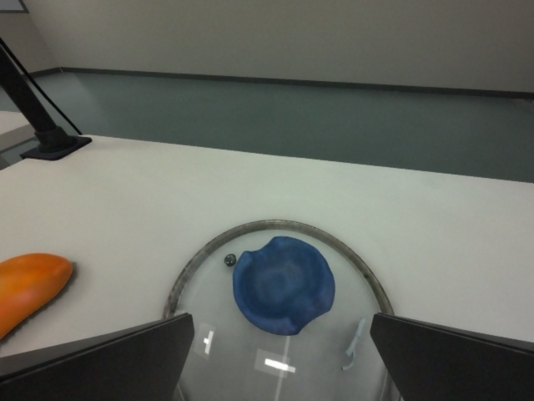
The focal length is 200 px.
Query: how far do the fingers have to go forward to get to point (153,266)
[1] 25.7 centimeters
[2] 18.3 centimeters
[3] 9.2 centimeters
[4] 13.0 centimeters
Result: 3
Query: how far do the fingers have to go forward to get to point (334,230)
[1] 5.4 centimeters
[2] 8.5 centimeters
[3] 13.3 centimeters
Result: 3
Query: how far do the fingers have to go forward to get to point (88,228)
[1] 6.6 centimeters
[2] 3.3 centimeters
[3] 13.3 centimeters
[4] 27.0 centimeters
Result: 3
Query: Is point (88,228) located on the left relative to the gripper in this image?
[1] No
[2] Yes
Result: 2
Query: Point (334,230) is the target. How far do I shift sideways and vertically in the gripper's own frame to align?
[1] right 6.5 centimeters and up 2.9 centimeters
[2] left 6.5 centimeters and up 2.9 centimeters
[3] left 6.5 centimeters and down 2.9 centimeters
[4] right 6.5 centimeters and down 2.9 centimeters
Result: 4
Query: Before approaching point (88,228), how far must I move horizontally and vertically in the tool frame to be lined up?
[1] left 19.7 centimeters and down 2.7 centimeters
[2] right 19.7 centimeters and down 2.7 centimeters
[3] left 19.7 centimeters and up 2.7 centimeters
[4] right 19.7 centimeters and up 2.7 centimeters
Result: 1
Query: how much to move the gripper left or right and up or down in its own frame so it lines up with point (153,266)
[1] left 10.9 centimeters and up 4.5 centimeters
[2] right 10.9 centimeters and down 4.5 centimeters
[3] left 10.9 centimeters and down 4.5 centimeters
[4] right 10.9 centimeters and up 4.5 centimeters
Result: 3
